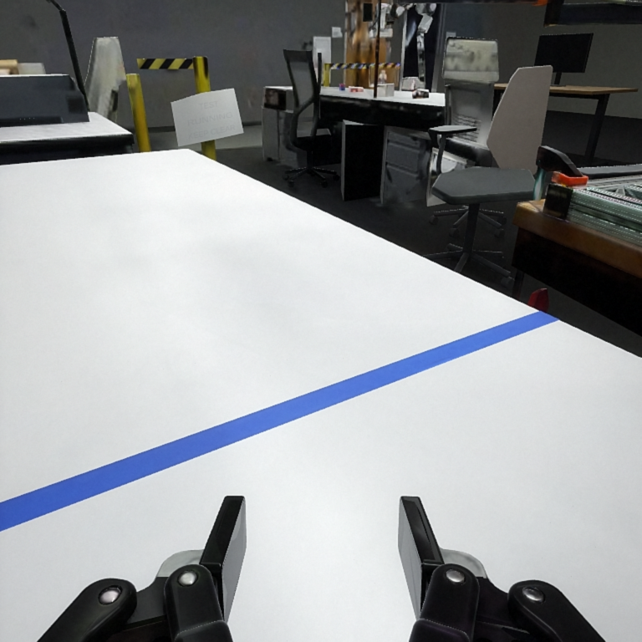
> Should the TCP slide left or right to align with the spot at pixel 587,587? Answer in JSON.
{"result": "right"}
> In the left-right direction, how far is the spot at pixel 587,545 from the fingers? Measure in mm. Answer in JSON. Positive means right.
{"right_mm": 147}
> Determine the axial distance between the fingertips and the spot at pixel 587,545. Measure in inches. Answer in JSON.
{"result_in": 3.0}
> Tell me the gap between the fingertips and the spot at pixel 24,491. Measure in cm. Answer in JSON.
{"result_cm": 22.5}
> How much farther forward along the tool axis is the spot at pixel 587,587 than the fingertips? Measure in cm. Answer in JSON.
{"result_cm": 5.3}
